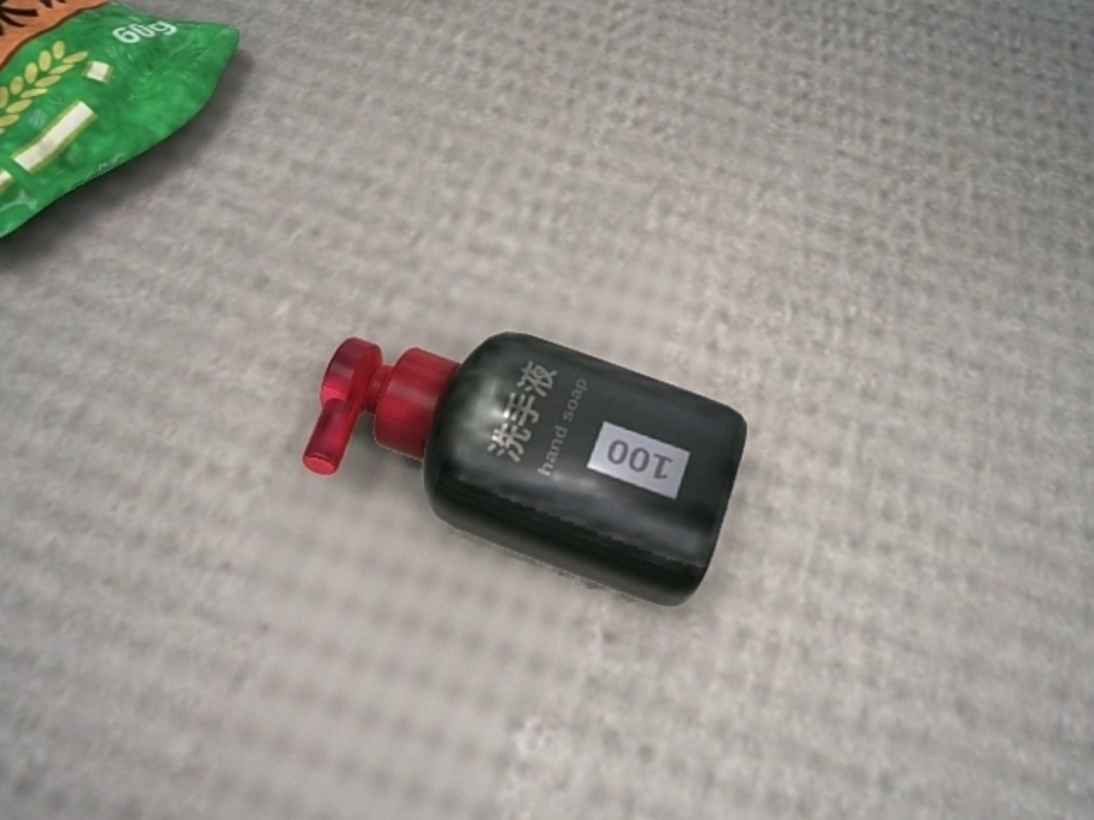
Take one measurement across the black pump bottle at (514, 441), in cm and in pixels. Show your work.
True size ≈ 10.0 cm
Edge pixels: (324, 373), (724, 516)
Size in pixels = sqrt((724 - 324)^2 + (516 - 373)^2) = 425 px
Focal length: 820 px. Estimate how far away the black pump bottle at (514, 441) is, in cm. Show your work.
Distance = focal length * true size / size in pixels = 820 * 10.0 / 425 = 19.3 cm
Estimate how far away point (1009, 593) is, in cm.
21.6
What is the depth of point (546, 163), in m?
0.272
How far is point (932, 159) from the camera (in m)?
0.284
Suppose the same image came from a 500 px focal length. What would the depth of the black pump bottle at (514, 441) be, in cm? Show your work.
Distance = focal length * true size / size in pixels = 500 * 10.0 / 425 = 11.8 cm
